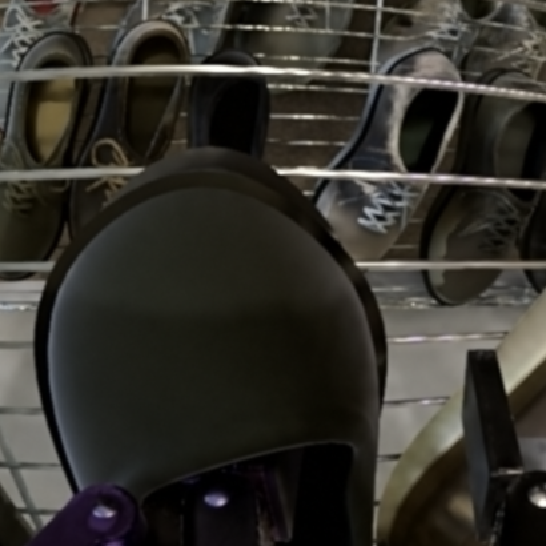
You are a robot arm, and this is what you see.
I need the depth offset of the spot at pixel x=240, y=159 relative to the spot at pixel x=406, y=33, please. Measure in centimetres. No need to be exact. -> about -47 cm
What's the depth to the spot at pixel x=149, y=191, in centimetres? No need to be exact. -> about 13 cm
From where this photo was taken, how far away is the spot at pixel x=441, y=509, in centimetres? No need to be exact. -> about 18 cm
